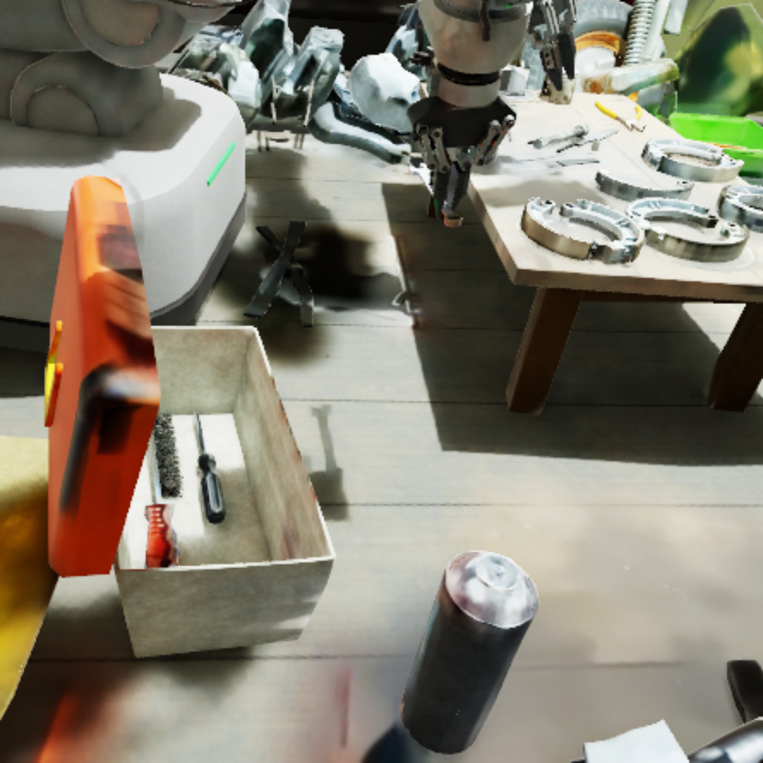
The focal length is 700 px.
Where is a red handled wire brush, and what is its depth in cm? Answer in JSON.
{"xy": [160, 549], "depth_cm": 68.5}
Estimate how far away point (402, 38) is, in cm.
158.8
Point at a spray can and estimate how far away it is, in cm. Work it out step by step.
Pixel: (455, 683)
Edges: (421, 638), (509, 667)
Span in the image = √((509 − 421)² + (667 − 638)²) = 93 px
True span ≈ 6.6 cm
Depth = focal length × true span / span in the image = 700 × 6.6 / 93 = 49.7 cm
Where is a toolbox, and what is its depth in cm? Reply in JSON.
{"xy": [127, 369], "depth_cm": 43.5}
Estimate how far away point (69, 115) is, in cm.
90.1
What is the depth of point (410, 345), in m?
1.056
